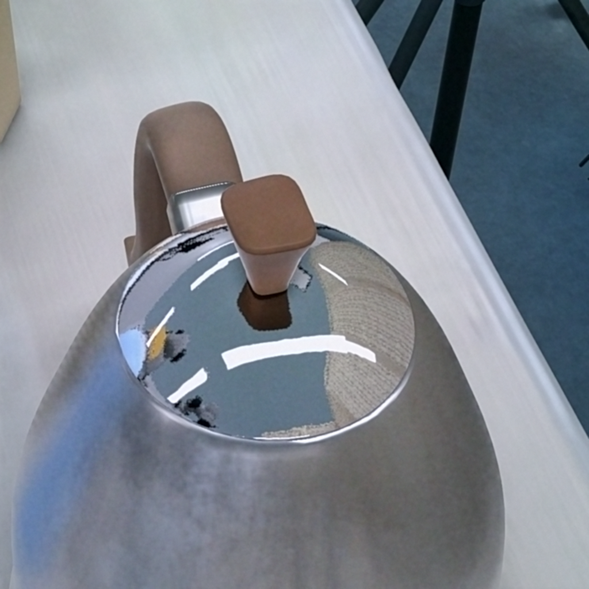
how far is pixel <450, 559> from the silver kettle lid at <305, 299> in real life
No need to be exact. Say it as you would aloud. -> eight centimetres
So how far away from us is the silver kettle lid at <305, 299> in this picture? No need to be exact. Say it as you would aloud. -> forty-five centimetres
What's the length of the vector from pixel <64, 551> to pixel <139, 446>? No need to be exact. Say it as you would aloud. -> five centimetres
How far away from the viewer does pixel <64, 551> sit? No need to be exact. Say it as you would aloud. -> forty-eight centimetres
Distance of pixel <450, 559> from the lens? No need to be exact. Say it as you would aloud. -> forty-eight centimetres
